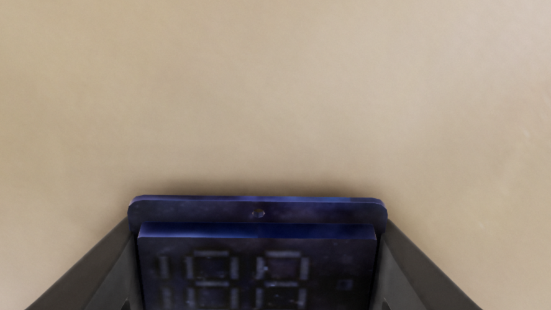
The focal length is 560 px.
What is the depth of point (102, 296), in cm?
7.9
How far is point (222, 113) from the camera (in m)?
0.10
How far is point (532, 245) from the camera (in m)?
0.11
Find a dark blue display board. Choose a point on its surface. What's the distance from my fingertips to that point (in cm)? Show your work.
Where the fingertips would meet: at (257, 240), depth ≈ 10.8 cm
Dark blue display board: at (270, 264), depth ≈ 9.5 cm
Ahead = object depth − fingertip depth = 9.5 − 10.8 = -1.3 cm
Right of the fingertips ≈ 0.3 cm
Down from the fingertips ≈ 0.0 cm
Straight-line distance = √(ahead² + right² + down²) = √((-1.3)² + 0.3² + 0.0²) = 1.3 cm
